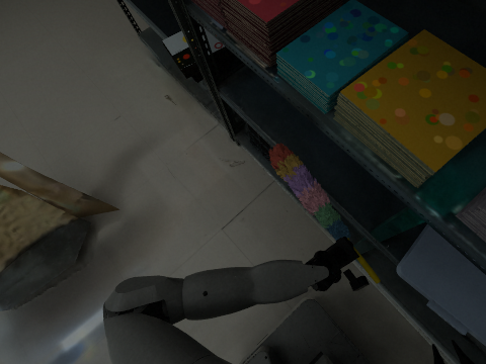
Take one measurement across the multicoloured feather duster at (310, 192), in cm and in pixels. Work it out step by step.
Real span ≈ 8.5 cm
Opposite edges: (300, 201), (320, 185)
Apparent span = sqrt((320 - 300)^2 + (201 - 185)^2) = 26 px
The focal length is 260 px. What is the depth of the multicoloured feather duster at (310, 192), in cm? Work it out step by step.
Depth = focal length * real span / apparent span = 260 * 8.5 / 26 = 85.0 cm
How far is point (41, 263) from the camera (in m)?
1.537
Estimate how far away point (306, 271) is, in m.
0.599
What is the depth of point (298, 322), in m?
1.163
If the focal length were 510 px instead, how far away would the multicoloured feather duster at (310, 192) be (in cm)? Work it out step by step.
Depth = focal length * real span / apparent span = 510 * 8.5 / 26 = 166.7 cm
